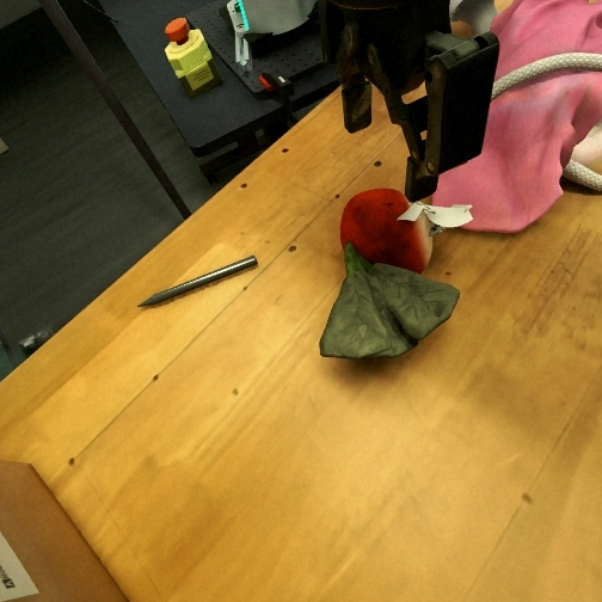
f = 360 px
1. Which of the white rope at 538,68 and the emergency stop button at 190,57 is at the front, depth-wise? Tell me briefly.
Closer: the white rope
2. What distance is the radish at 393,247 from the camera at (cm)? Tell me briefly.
Roughly 31.1 cm from the viewpoint.
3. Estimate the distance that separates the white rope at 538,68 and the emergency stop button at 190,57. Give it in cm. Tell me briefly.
Roughly 59.1 cm.
